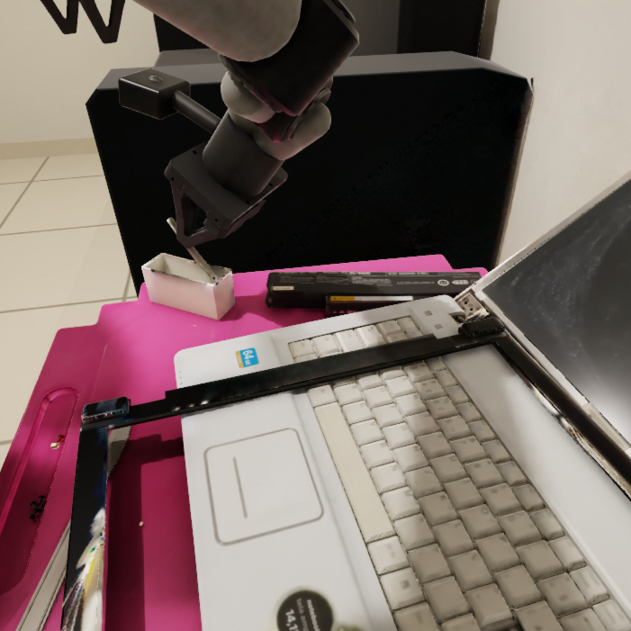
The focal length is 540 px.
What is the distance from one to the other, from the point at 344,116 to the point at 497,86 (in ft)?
0.992

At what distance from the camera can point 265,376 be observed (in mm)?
401

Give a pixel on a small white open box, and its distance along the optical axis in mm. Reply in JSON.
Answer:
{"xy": [177, 292], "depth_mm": 528}

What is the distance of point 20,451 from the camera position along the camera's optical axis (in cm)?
39.9

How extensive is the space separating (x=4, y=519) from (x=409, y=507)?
0.267 m

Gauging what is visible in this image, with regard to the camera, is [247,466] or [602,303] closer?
[247,466]

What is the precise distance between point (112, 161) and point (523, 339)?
86.4 cm

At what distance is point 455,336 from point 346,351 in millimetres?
88

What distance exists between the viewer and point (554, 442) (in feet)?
1.141

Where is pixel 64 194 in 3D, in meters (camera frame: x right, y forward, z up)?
(-0.924, 1.962, 0.443)

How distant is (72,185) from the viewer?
2.030 metres

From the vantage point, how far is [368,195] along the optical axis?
1135 mm

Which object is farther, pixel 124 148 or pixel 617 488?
pixel 124 148

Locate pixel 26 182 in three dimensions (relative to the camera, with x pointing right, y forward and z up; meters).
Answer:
(-1.122, 2.069, 0.517)

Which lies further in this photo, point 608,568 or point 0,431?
point 0,431

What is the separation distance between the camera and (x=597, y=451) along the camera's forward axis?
13.08 inches

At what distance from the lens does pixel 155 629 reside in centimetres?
29.6

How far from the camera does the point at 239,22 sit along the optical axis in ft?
0.738
